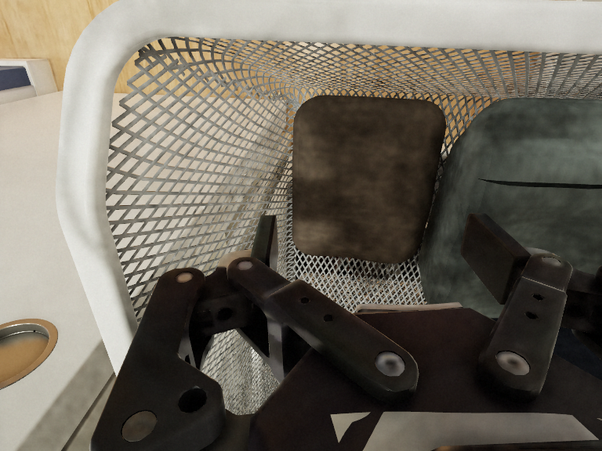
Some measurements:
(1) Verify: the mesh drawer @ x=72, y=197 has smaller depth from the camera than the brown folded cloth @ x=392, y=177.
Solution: yes
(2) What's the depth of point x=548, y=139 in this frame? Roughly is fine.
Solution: 0.15 meters
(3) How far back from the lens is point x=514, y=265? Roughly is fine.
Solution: 0.12 meters
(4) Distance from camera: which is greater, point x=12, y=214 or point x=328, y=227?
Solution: point x=12, y=214
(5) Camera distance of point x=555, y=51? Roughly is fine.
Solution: 0.09 meters
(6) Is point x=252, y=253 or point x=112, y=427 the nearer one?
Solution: point x=112, y=427
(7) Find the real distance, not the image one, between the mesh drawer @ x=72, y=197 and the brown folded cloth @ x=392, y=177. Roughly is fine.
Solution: 0.16 meters
